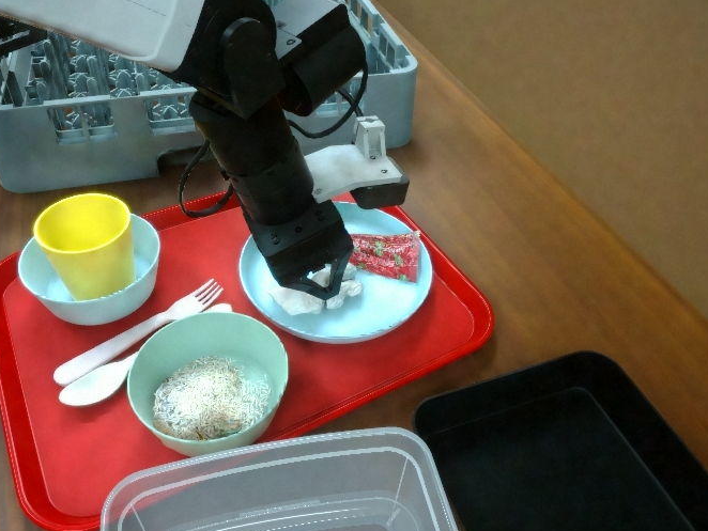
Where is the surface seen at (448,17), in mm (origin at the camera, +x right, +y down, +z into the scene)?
(142, -373, 904)

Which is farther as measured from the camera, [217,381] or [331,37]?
[217,381]

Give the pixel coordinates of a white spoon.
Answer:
[107,381]

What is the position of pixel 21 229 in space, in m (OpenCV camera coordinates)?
(-0.349, -0.038, 0.629)

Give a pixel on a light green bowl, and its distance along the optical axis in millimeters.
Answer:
(200, 339), 507 millimeters

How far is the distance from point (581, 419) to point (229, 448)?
286 mm

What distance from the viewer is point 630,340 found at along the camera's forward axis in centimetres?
57.3

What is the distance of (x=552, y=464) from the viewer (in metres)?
0.475

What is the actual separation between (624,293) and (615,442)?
18.1 cm

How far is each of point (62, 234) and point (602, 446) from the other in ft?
1.617

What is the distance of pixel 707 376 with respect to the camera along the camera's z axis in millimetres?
548

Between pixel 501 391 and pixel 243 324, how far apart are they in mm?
217

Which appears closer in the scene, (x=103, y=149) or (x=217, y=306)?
(x=217, y=306)

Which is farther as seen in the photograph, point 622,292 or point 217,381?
point 622,292

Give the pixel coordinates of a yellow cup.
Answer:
(82, 233)

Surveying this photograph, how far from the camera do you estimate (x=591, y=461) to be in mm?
479

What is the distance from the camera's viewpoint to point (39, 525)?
0.402 meters

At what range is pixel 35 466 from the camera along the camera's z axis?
442 mm

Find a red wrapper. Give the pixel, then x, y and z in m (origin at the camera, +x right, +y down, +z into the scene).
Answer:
(378, 250), at (0.024, -0.015, 0.609)

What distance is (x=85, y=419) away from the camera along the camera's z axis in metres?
0.474

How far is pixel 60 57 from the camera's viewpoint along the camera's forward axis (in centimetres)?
79.0

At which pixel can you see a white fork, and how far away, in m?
[131, 337], 0.523 m
